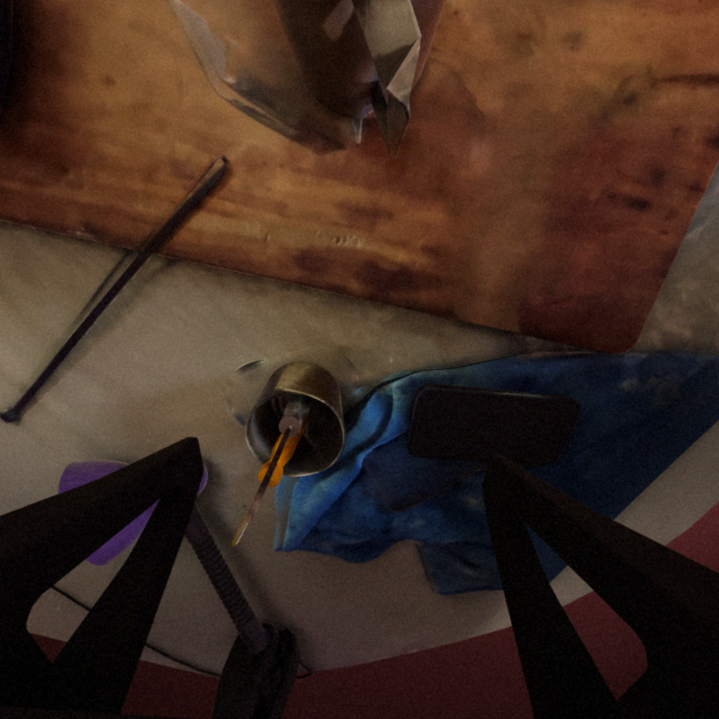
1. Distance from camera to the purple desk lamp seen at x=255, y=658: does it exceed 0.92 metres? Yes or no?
no
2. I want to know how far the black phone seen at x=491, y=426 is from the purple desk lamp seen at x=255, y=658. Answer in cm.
approx. 36.4 centimetres
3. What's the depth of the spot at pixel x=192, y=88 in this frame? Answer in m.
approx. 0.303 metres
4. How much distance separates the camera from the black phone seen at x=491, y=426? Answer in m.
approx. 0.355 metres
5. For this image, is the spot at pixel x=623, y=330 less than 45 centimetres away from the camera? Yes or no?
yes
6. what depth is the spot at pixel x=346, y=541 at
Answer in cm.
approx. 39.3 centimetres
